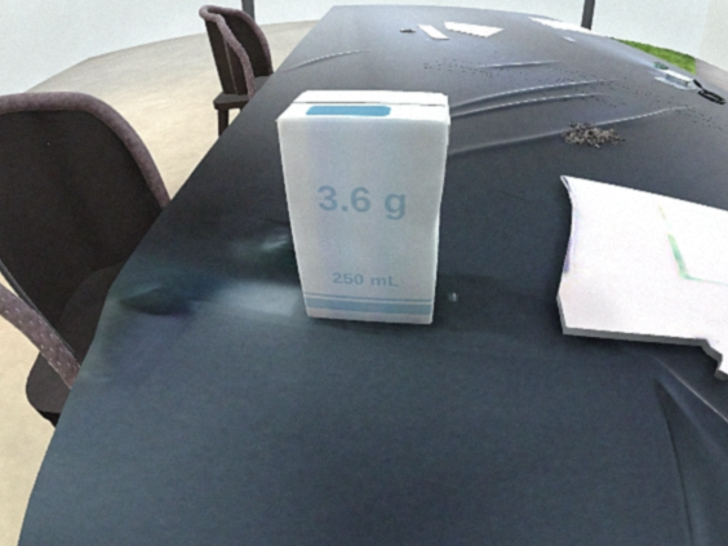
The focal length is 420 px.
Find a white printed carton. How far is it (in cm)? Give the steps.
Location: (386, 222)
Edge pixels: (288, 203), (439, 208)
Size in the image = sqrt((439 - 288)^2 + (208 - 203)^2) = 151 px
Actual size: about 6.2 cm
Distance from the camera = focal length * actual size / size in the image = 420 * 6.2 / 151 = 17.2 cm
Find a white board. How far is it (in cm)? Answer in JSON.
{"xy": [698, 279], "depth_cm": 22.8}
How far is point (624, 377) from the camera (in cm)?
18.1
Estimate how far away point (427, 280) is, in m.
0.188
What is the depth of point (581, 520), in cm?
12.7
